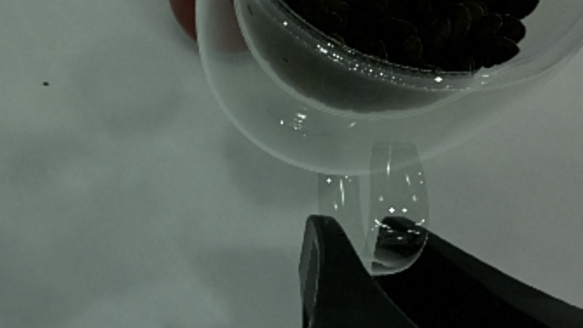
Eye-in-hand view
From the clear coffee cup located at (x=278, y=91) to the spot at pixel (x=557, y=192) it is 302 millimetres.
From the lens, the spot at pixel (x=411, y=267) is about 106 millimetres away.
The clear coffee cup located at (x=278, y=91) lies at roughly 92 millimetres from the camera.
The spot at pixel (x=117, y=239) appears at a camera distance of 246 millimetres.
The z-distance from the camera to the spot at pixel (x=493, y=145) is 332 millimetres.
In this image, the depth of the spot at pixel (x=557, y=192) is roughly 333 millimetres.
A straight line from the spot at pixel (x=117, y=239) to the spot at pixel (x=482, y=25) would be 227 millimetres long.
